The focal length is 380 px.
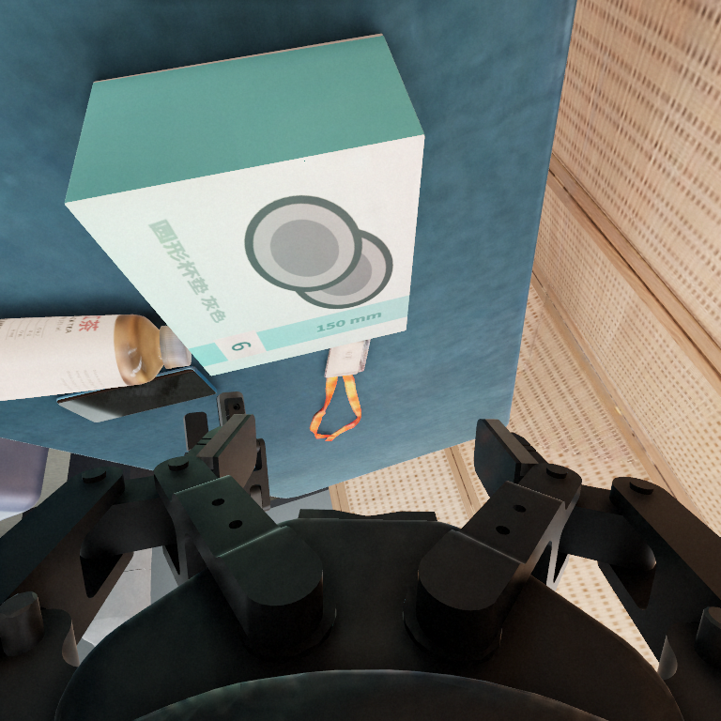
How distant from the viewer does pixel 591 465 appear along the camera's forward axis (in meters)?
1.11

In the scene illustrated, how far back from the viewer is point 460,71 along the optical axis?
0.815 ft

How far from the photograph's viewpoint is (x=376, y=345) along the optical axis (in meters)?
0.52

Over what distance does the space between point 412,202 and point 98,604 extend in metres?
0.20

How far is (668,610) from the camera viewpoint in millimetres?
74

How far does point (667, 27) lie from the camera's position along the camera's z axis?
0.52 meters

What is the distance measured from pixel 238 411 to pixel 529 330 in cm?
123.5

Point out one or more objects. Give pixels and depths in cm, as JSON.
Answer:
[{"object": "drink bottle", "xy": [62, 360], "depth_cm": 31.1}, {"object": "white badge", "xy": [344, 361], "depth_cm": 52.3}]

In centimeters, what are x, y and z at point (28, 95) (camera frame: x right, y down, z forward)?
(-18.1, -14.5, 20.6)

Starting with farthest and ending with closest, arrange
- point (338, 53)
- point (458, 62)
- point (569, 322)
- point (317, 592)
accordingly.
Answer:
point (569, 322) > point (458, 62) > point (338, 53) > point (317, 592)

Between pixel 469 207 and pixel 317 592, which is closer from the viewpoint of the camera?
pixel 317 592

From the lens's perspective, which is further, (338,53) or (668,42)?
(668,42)

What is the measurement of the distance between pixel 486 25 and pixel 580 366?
1192 mm

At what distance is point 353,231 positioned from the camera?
212mm

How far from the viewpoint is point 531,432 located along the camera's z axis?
4.004 feet

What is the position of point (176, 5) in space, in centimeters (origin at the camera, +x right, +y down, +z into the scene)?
(-9.3, -17.9, 19.0)

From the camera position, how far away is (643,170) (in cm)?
65.8

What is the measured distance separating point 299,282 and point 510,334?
0.45 meters
